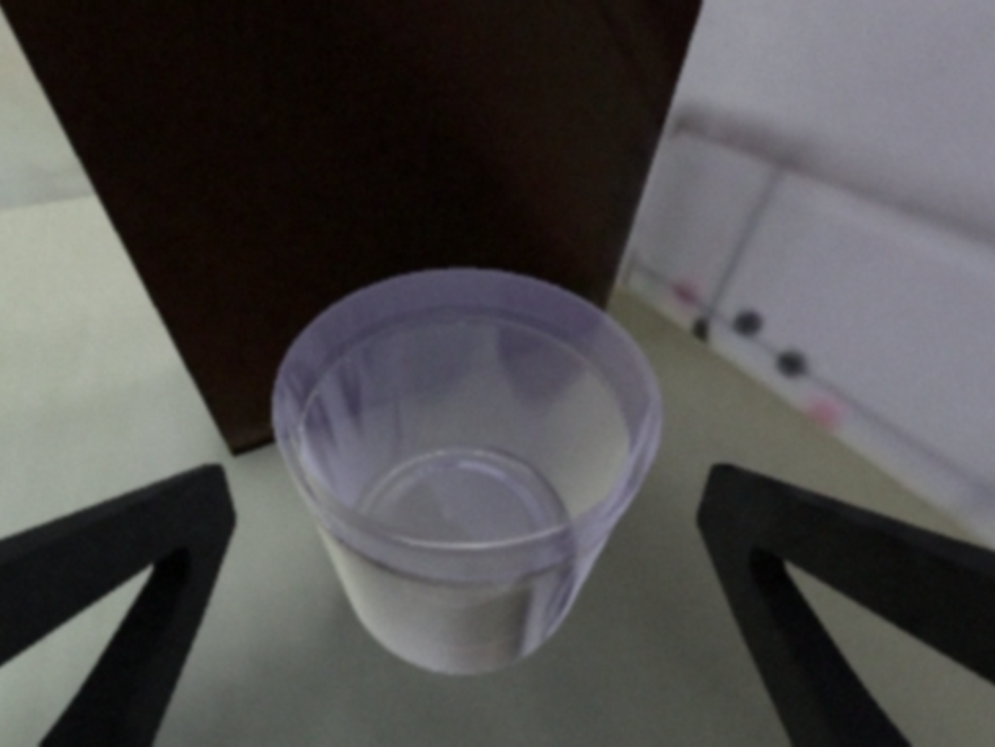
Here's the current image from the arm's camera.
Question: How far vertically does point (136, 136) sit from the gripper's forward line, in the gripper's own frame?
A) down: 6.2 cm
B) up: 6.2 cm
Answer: B

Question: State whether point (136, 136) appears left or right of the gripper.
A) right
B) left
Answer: B

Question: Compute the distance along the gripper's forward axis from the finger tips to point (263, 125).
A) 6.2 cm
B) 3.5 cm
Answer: A

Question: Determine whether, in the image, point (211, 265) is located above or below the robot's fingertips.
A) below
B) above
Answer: B

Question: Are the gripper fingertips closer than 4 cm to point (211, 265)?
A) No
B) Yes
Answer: A

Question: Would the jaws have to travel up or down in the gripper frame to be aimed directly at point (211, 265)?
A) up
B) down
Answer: A

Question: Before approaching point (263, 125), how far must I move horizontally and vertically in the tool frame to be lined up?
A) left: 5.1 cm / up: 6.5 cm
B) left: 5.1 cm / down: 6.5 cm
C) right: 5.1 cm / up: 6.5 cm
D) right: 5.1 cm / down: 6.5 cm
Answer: A

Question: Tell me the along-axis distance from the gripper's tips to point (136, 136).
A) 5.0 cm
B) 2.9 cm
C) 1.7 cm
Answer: A

